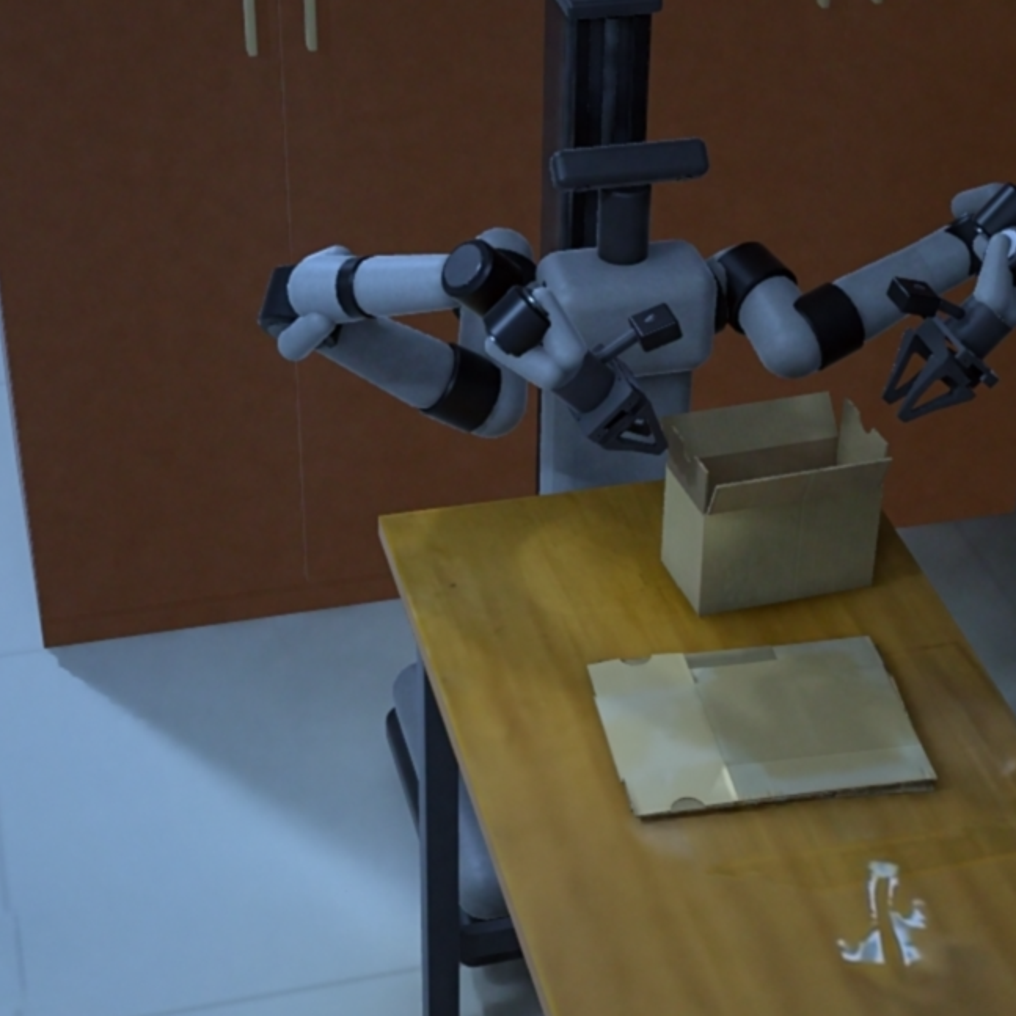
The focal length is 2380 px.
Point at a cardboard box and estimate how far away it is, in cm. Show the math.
Position in the image: (757, 523)
Opposite edges: (662, 519), (882, 485)
Span in pixels = sqrt((882 - 662)^2 + (519 - 485)^2) = 223 px
True span ≈ 23.4 cm
Distance from the camera = focal length * true span / span in pixels = 2380 * 23.4 / 223 = 249.7 cm
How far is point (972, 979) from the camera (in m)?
2.07
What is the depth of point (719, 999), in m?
2.04
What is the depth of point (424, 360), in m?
2.61
